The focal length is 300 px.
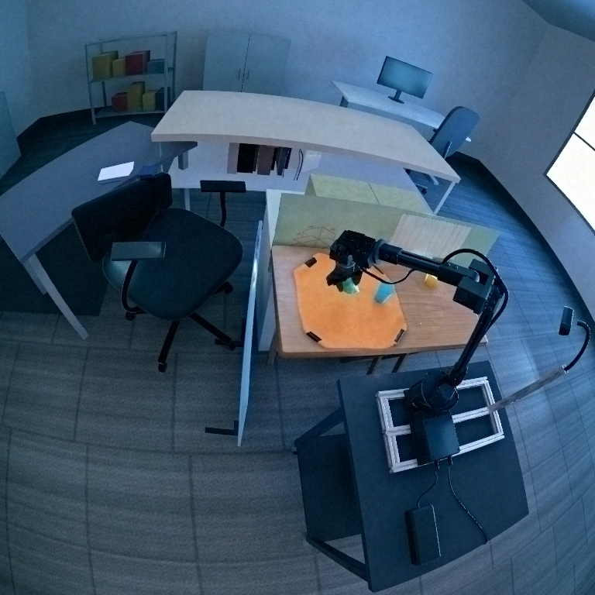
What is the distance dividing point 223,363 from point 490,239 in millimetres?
1303

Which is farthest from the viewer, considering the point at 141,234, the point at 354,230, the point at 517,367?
the point at 517,367

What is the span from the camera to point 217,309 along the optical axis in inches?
61.48

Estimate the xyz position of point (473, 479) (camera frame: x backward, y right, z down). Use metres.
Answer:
(-0.559, 0.450, 0.464)

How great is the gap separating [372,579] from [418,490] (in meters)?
0.231

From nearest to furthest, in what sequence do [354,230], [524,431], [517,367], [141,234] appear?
[354,230] → [141,234] → [524,431] → [517,367]

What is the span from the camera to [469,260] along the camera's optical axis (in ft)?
3.303

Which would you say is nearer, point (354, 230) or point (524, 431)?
point (354, 230)

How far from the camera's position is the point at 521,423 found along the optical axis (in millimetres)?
1478

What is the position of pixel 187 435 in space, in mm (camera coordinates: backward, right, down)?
(-1151, -486, 614)

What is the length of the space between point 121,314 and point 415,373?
4.754 ft

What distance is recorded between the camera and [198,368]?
1.349 m

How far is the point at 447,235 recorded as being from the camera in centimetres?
90.0

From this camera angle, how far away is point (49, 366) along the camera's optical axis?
3.706ft

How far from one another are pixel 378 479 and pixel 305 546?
0.801 metres

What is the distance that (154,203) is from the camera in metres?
1.133

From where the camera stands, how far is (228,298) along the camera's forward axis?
1617 millimetres

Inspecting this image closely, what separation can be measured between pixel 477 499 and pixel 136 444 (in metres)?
1.297

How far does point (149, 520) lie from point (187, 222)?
1302 mm

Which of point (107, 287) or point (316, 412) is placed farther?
point (107, 287)

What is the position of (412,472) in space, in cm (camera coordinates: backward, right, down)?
(-55.8, 26.3, 40.1)

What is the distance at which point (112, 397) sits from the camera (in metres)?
1.156

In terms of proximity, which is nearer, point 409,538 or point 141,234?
point 409,538
